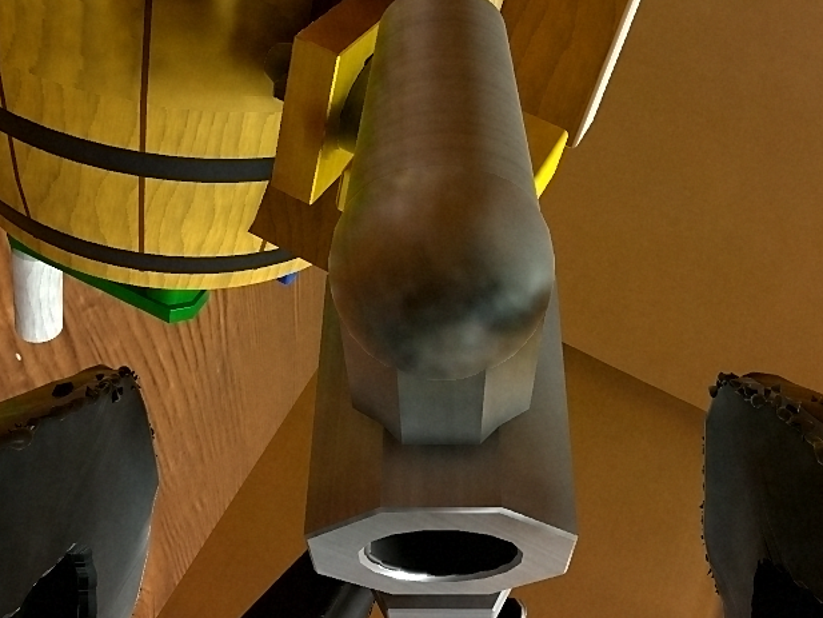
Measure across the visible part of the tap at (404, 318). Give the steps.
Actual size ≈ 2.1 cm
Opposite edges: (321, 326), (558, 306)
Size in pixels = √((558 − 321)² + (326 − 306)²) = 238 px
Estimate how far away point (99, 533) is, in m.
0.064
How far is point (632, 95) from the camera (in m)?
0.727
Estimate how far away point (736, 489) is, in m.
0.068
